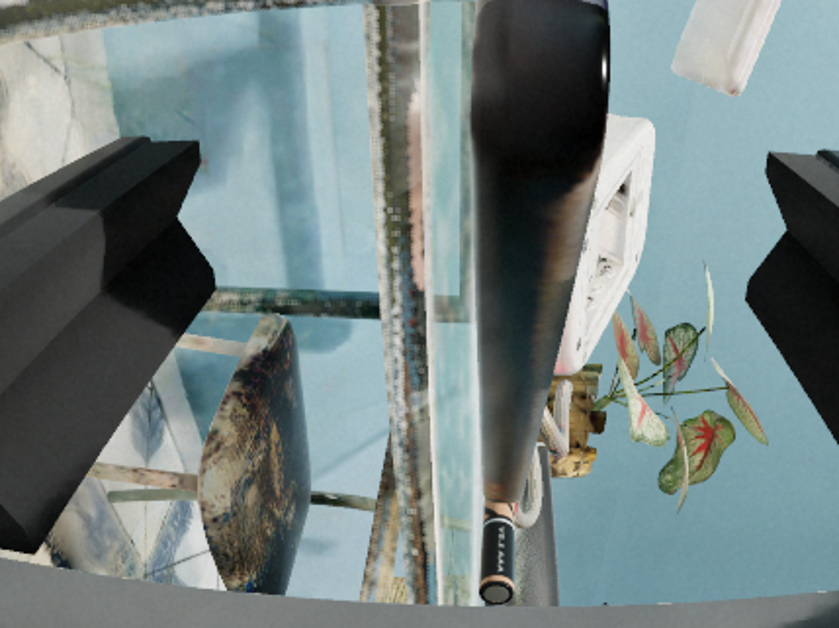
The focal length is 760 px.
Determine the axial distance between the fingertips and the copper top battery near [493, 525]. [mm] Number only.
72
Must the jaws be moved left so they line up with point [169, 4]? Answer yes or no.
Yes.
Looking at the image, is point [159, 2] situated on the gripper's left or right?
left
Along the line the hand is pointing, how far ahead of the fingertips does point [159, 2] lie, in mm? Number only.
199
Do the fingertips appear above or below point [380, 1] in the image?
Below.
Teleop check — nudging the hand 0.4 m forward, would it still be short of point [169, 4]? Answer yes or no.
No.
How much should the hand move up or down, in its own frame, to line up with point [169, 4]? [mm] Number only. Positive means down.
-23
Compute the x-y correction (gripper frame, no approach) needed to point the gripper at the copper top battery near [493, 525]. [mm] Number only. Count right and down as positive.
(2, 130)
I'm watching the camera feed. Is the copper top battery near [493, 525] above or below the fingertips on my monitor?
Below.
